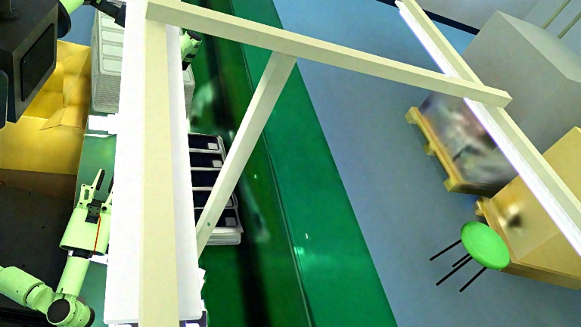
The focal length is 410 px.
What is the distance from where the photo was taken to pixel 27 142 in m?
1.831

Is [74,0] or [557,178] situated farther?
[74,0]

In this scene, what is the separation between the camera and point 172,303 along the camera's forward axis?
16.64 inches

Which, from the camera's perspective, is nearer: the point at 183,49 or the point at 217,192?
the point at 217,192

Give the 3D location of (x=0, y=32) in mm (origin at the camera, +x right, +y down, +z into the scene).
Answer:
(-675, -304, 962)

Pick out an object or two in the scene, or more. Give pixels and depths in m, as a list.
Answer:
- white tray (234,235): 1.522 m
- black phone case (200,144): 1.771 m
- off-white post (252,130): 1.012 m

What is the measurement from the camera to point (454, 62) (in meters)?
1.307

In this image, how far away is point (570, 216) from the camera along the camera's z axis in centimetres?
94.5

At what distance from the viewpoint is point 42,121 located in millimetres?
1765

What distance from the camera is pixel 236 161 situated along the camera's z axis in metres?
1.084

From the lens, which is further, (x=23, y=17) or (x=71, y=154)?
(x=71, y=154)

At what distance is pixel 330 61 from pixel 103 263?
95.6 centimetres

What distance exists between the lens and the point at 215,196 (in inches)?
46.40

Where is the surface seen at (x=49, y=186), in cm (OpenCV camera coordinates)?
(-120.6, 11.5, 206.9)

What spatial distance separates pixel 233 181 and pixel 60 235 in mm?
1072

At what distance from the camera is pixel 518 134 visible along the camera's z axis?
3.571ft

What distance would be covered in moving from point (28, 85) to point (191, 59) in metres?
0.603

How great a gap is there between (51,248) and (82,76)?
817 millimetres
